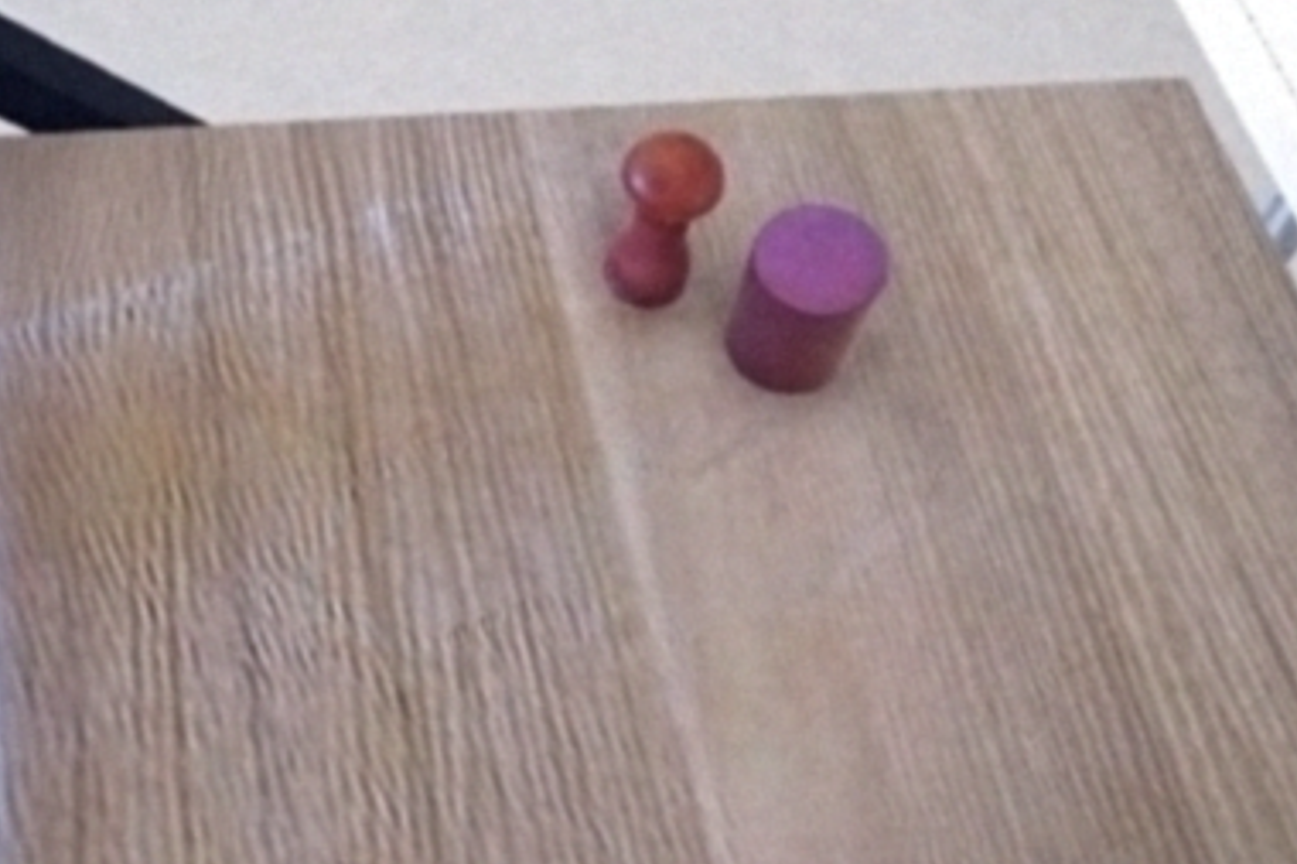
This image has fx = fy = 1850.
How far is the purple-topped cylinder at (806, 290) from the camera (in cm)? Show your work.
True size ~ 5.6 cm
Edges: (763, 389), (843, 209)
Size in pixels = sqrt((843 - 763)**2 + (389 - 209)**2) = 197 px
Distance = focal length * true size / size in pixels = 1850 * 5.6 / 197 = 52.6 cm
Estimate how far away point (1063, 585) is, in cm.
50.4
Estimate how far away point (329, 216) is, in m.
0.54
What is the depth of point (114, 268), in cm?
51.9
